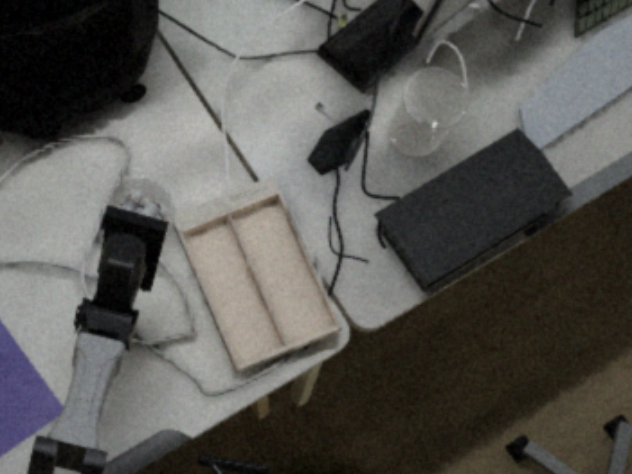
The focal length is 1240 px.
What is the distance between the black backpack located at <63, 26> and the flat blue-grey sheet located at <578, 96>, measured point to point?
0.94 m
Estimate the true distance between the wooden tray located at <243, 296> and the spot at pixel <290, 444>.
0.76 m
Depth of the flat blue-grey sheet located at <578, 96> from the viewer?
2.26 m
